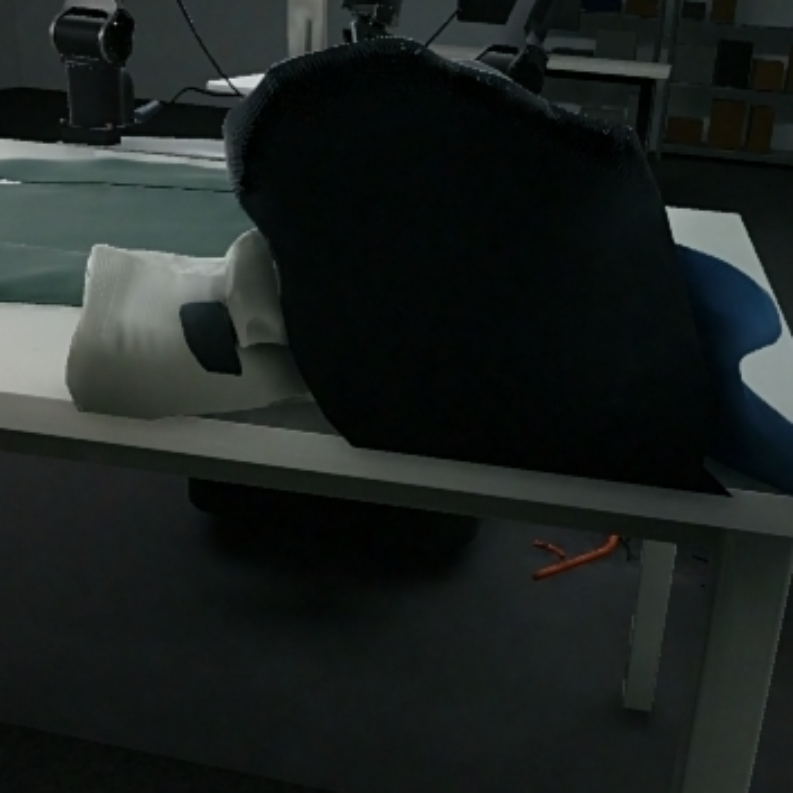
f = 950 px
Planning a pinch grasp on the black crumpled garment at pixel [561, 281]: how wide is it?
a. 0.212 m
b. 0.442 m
a

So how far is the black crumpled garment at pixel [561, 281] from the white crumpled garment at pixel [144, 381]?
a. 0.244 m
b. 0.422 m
a

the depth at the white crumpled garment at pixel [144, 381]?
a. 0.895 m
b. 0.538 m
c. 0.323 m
b

